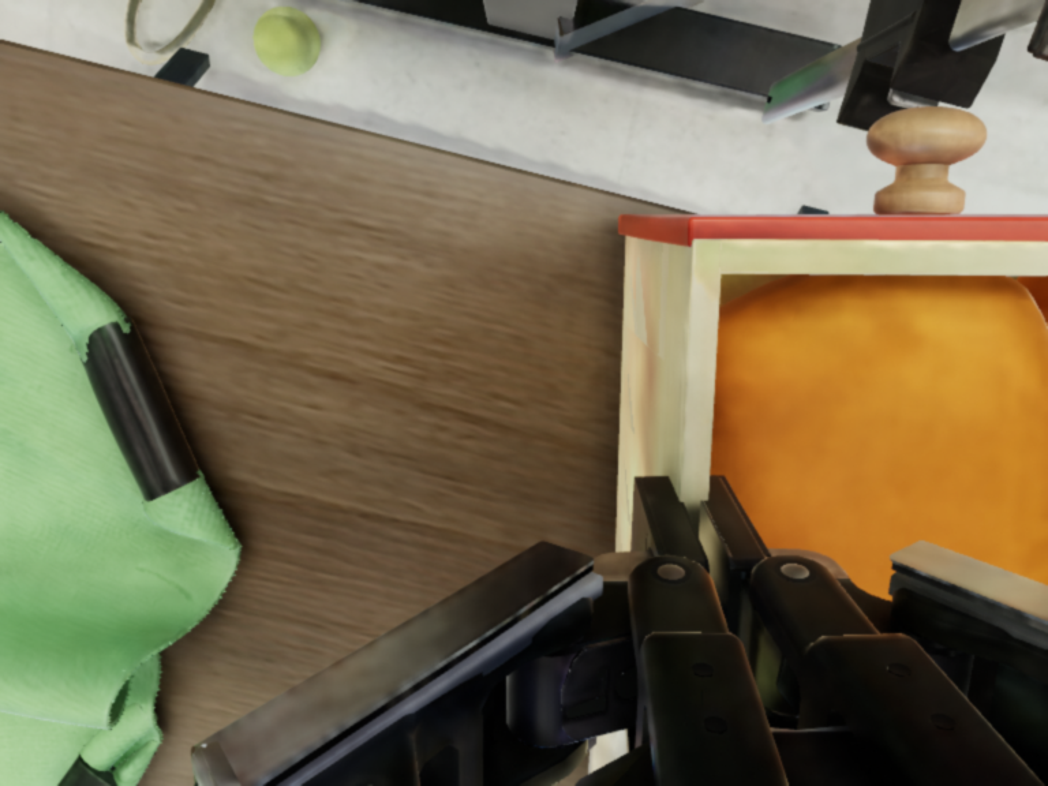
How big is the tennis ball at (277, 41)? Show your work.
True size ≈ 6.3 cm
Edges: (253, 41), (320, 41)
Size in the image = 320 - 253 = 67 px
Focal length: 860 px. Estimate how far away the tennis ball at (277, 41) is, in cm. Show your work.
Depth = focal length × true size / size in the image = 860 × 6.3 / 67 = 80.9 cm
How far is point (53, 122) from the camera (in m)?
0.23
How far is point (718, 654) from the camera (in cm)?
9.7
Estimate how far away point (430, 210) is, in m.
0.24
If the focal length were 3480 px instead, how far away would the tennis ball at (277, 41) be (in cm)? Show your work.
Depth = focal length × true size / size in the image = 3480 × 6.3 / 67 = 327.2 cm
